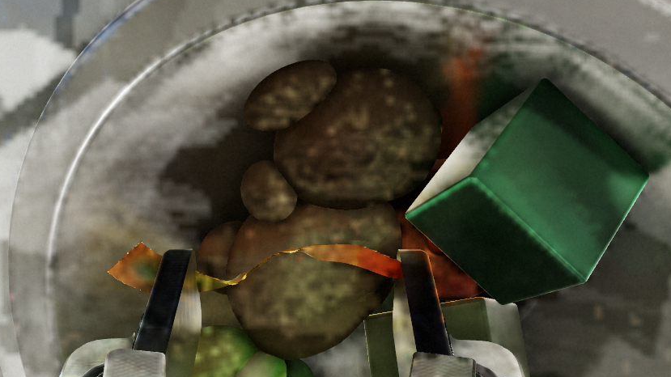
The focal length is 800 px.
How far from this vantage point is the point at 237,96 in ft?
0.57

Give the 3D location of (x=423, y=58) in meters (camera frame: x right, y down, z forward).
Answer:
(0.018, -0.027, 0.168)

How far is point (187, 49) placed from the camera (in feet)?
0.45

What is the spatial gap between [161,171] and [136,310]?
35 mm

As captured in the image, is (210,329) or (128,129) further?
(210,329)

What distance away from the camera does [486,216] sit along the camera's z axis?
0.15m

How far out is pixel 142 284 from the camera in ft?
0.56

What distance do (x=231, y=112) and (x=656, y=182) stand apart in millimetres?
90

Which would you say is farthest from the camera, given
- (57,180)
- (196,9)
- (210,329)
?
(210,329)

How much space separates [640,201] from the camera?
0.552 feet

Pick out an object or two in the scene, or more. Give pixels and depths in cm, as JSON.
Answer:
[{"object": "dark green block", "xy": [532, 209], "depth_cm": 14.7}]

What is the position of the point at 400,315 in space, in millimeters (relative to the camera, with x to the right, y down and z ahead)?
(13, 26, 166)

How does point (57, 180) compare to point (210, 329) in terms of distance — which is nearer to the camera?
point (57, 180)

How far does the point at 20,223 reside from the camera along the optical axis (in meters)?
0.16

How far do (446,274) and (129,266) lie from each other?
2.84 inches

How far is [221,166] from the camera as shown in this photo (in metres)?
0.19

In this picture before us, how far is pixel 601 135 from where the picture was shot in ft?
0.52

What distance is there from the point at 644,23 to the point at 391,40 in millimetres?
61
